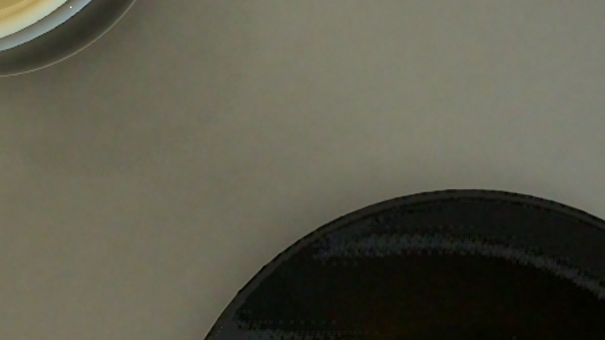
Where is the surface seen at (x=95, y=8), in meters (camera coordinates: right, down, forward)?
(-0.053, -0.041, 0.341)

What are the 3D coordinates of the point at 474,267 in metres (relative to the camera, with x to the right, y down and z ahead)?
(0.044, 0.025, 0.327)

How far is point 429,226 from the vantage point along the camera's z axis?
1.064 feet

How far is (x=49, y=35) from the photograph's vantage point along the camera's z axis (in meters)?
0.336

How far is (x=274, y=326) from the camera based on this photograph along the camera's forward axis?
0.330m

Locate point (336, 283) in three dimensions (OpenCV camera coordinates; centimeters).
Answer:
(0.9, 2.9, 33.0)

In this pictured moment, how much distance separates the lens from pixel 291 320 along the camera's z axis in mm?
331

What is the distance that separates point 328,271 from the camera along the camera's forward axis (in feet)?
1.078

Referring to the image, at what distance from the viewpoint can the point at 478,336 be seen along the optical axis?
330 millimetres

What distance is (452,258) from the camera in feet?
1.073

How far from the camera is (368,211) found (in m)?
0.323

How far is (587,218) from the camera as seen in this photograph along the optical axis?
1.029 ft
